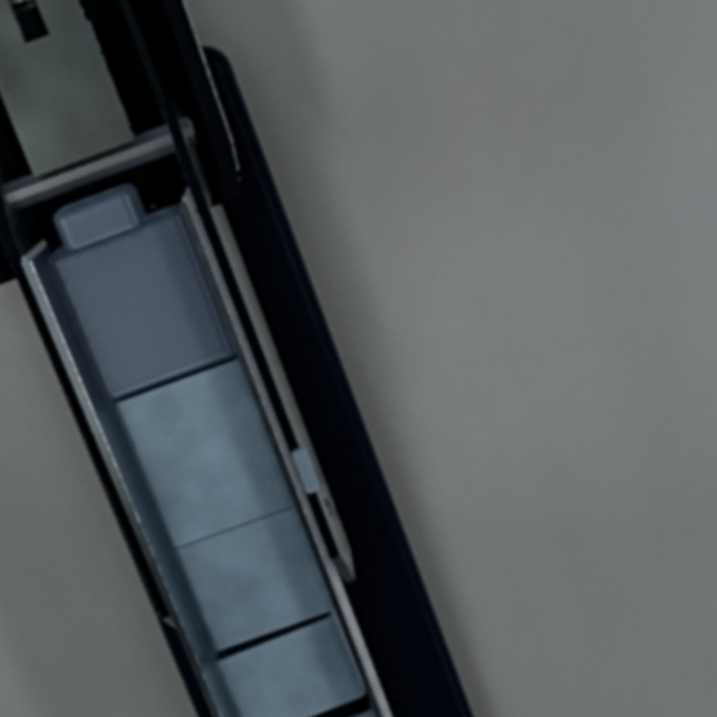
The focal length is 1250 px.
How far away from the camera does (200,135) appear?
122 millimetres

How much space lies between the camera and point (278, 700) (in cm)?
12.6

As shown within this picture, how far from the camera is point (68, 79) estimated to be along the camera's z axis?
0.364ft

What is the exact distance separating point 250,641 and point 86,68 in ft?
0.198

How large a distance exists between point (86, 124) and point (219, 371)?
1.01 inches

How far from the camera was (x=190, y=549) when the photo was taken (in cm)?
12.1

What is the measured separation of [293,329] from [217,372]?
0.071ft

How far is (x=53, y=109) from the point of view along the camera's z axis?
11.1cm

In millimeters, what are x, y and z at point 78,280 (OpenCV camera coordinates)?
(-26, -7, 114)

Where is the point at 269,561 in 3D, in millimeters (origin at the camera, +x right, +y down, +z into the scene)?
(-9, 20, 122)

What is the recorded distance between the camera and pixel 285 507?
0.398 feet

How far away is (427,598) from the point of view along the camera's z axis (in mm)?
147

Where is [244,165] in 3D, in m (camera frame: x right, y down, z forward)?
(-0.012, -0.021, 0.133)

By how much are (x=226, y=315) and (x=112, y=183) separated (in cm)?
2.2

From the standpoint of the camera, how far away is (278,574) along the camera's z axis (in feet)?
0.402

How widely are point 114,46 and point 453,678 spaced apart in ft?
0.269

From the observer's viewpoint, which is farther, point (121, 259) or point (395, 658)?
point (395, 658)

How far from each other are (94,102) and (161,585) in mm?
45

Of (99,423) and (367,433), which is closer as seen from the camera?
(99,423)

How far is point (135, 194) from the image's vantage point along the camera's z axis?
0.115m
